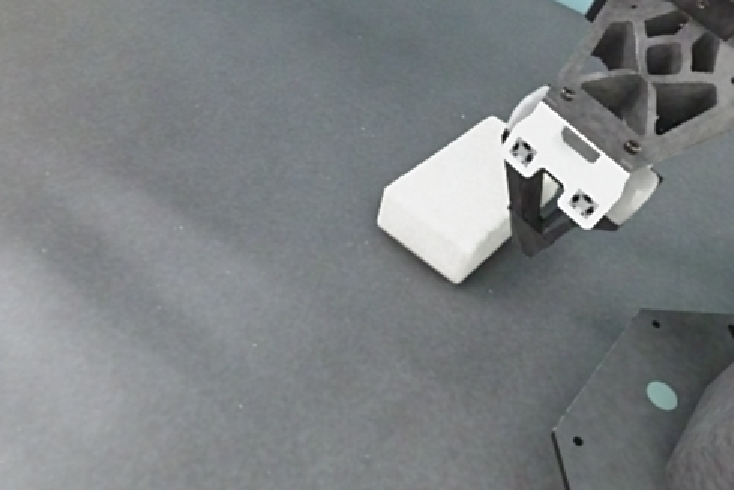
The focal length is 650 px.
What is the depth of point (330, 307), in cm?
31.7
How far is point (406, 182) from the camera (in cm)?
34.5
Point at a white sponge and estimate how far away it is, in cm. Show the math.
Location: (466, 215)
Opposite edges: (428, 159), (503, 241)
Size in pixels = √((503 − 428)² + (241 − 159)²) = 111 px
True size ≈ 6.2 cm
Depth = focal length × true size ÷ size in pixels = 650 × 6.2 ÷ 111 = 36.3 cm
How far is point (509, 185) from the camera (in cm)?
29.0
